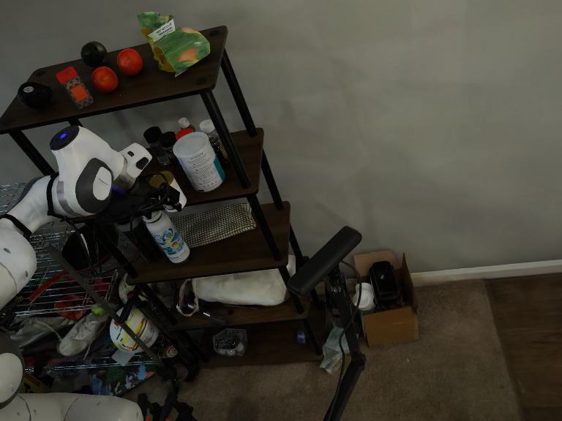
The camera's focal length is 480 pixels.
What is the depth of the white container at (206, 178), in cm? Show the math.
True size: about 9.9 cm
Edges: (188, 177), (219, 162)
Size in the image = sqrt((219 - 188)^2 + (177 - 162)^2) = 34 px
Distance = focal length * true size / size in the image = 480 * 9.9 / 34 = 139.8 cm
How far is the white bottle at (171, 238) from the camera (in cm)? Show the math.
True size: about 7.5 cm
Edges: (160, 246), (179, 233)
Size in the image = sqrt((179 - 160)^2 + (246 - 233)^2) = 23 px
Distance = focal length * true size / size in the image = 480 * 7.5 / 23 = 156.5 cm
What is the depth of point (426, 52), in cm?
140.8
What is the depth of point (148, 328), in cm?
200.7
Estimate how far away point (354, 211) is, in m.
1.918
